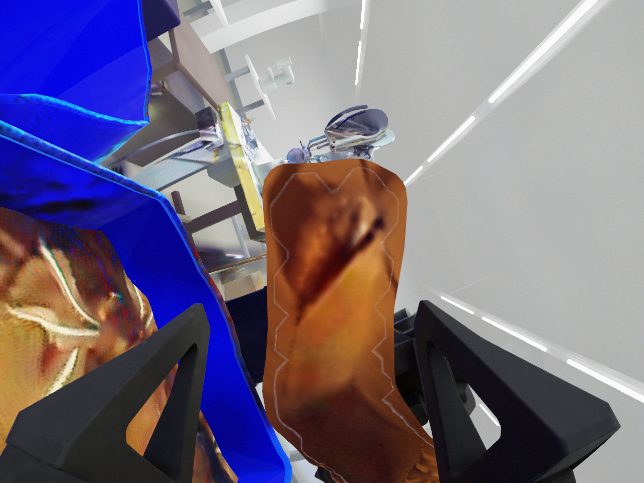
how far is it pixel [77, 331] to the brown board located at [210, 271]
Answer in a sentence.
=> The actual distance between pixel [77, 331] and the brown board located at [210, 271] is close to 96.6 cm.
The brown board located at [210, 271]: how much farther than the grey sewing machine located at [348, 132]? Answer in a sentence.
=> Seen from the camera, the brown board located at [210, 271] lies further off than the grey sewing machine located at [348, 132] by about 38.2 cm.
please estimate depth for pixel [312, 254]
Answer in a sentence.
=> The camera's distance to pixel [312, 254] comes out to 10.2 cm.
i need the depth for pixel [77, 331]
Answer in a sentence.
=> Pixel [77, 331] has a depth from the camera of 27.5 cm.
From where this photo was taken, how far away is pixel [355, 235]? Answer in a sentence.
=> Seen from the camera, pixel [355, 235] lies at a depth of 10.2 cm.
Camera distance of pixel [55, 349]? Answer in a sentence.
=> Judging by eye, pixel [55, 349] is 22.7 cm from the camera.
What's the depth to pixel [253, 164]? Answer in a sentence.
=> In camera coordinates, pixel [253, 164] has a depth of 111.5 cm.
